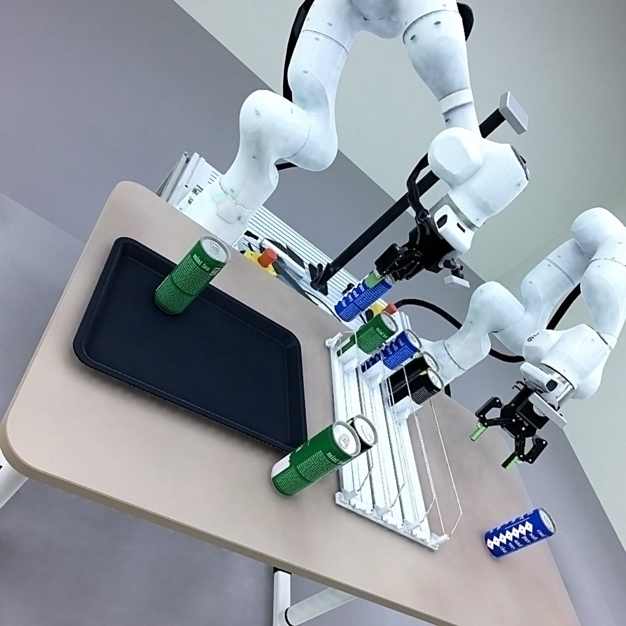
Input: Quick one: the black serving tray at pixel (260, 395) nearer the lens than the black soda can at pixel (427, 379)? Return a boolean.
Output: true
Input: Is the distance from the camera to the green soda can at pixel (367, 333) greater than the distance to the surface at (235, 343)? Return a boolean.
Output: true
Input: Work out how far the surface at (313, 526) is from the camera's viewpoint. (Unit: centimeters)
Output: approximately 71.2 centimetres
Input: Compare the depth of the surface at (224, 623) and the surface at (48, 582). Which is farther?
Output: the surface at (224, 623)
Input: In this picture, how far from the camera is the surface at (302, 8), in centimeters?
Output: approximately 104.4 centimetres
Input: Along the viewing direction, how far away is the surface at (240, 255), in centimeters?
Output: approximately 104.0 centimetres
